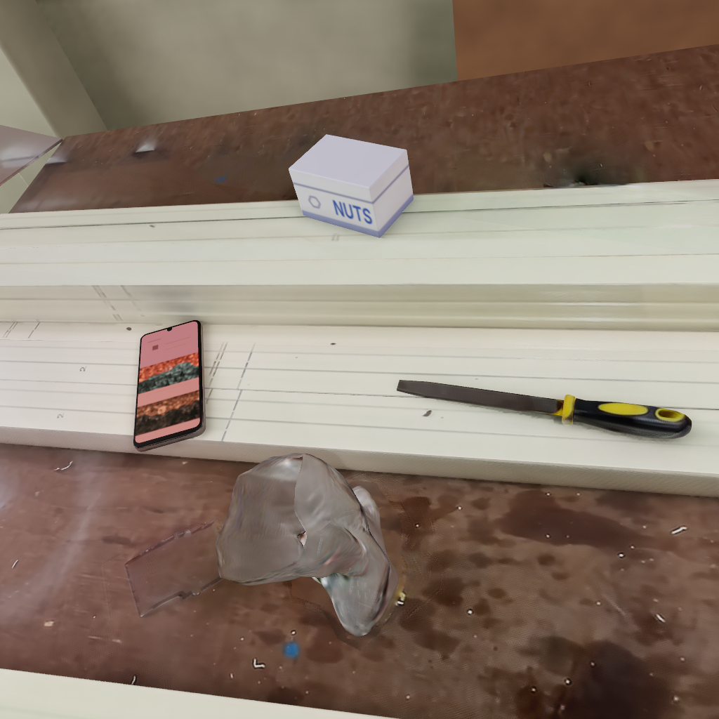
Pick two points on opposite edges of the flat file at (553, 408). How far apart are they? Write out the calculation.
Real span: about 25.9 cm
Opposite edges: (396, 387), (691, 427)
Span in pixels = sqrt((691 - 396)^2 + (427 - 387)^2) = 298 px
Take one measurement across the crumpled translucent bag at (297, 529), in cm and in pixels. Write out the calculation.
Real span: about 14.8 cm
Opposite edges: (231, 500), (397, 573)
Span in pixels = sqrt((397 - 231)^2 + (573 - 500)^2) = 181 px
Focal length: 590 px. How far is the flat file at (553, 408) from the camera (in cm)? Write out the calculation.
Depth = focal length * real span / span in pixels = 590 * 25.9 / 298 = 51.3 cm
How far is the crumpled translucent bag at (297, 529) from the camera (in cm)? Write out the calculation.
Depth = focal length * real span / span in pixels = 590 * 14.8 / 181 = 48.2 cm
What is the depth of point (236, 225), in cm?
82.4
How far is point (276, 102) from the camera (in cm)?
168.3
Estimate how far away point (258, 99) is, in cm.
168.2
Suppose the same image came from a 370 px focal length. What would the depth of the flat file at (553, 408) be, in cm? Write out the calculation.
Depth = focal length * real span / span in pixels = 370 * 25.9 / 298 = 32.2 cm
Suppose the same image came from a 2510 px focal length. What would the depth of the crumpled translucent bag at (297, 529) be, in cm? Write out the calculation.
Depth = focal length * real span / span in pixels = 2510 * 14.8 / 181 = 205.2 cm
